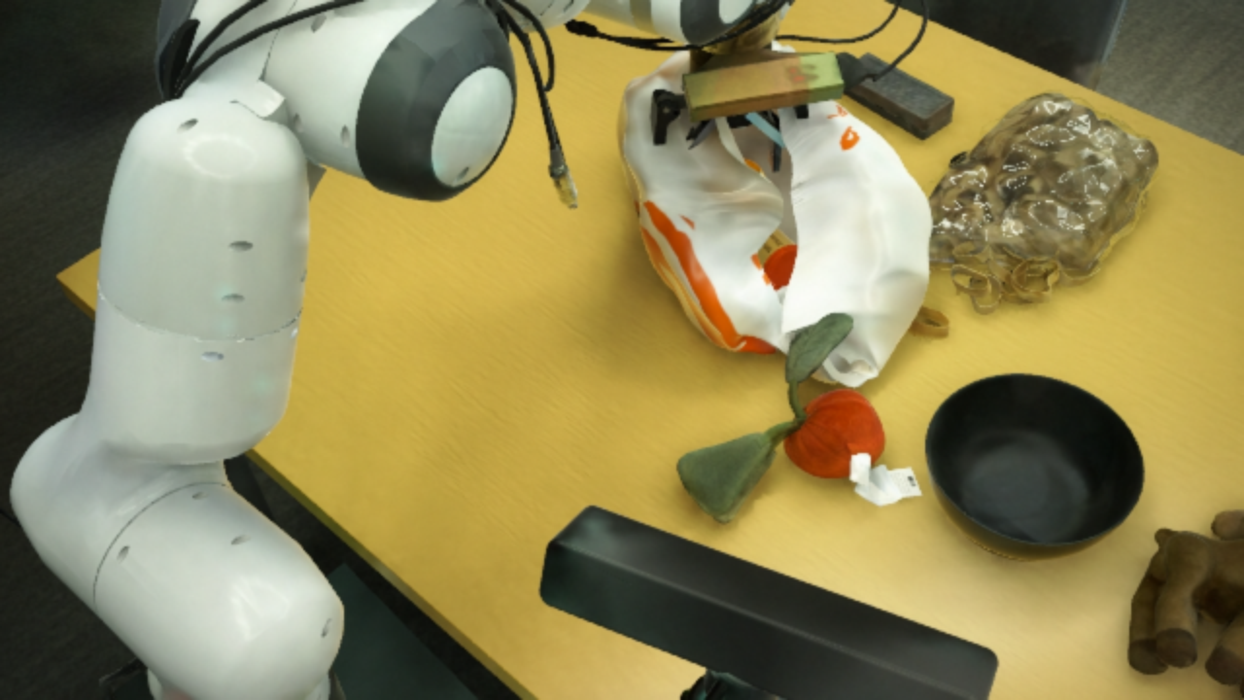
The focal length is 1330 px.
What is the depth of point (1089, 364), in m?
1.212
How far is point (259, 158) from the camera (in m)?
0.681
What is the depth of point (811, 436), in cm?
111.2
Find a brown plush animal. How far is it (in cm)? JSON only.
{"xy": [1176, 584], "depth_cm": 100.6}
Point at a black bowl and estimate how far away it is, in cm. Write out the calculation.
Location: (1007, 459)
Endpoints: (927, 467), (1144, 467)
Span in pixels = 1144 - 927 = 217 px
True span ≈ 16.9 cm
Depth = focal length * true span / span in pixels = 1330 * 16.9 / 217 = 103.6 cm
